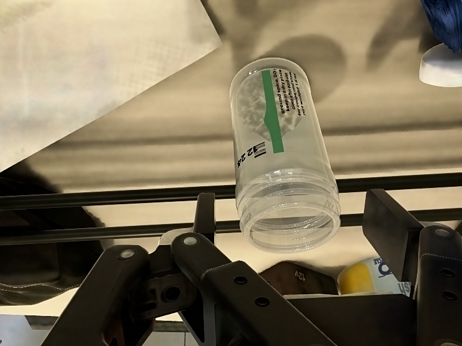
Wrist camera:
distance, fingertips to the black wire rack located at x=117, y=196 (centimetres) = 11
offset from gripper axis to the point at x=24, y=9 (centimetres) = 12 left / 8 up
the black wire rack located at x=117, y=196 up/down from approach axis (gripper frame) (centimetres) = 2 down
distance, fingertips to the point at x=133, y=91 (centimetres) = 10
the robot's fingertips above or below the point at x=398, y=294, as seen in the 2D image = above
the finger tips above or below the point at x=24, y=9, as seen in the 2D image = below
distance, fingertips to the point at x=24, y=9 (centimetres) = 15
